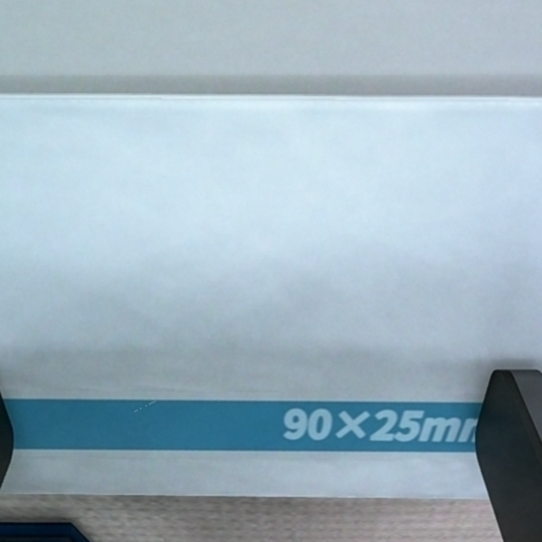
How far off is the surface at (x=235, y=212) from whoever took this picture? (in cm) 8.8 cm
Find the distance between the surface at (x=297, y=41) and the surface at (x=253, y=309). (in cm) 4.0 cm
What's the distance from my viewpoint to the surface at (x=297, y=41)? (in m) 0.089 m
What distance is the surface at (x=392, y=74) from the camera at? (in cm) 8.5 cm
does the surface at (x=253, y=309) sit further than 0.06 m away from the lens yes
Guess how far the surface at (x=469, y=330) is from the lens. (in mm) 104 mm
